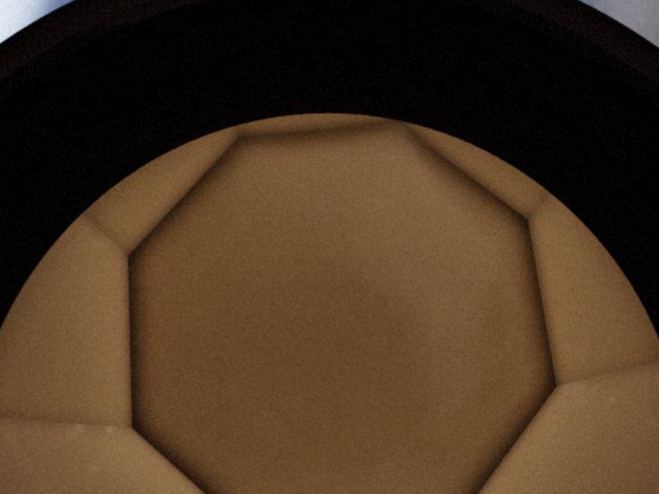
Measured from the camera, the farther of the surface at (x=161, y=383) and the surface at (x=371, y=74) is the surface at (x=161, y=383).
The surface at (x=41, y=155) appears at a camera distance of 1.7 cm.
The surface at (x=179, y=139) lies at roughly 1.8 cm from the camera.
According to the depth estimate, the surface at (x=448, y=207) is 4.4 cm from the camera.
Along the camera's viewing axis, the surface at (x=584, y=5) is 1.7 cm out.
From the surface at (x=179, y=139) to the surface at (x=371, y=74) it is 0.5 cm.
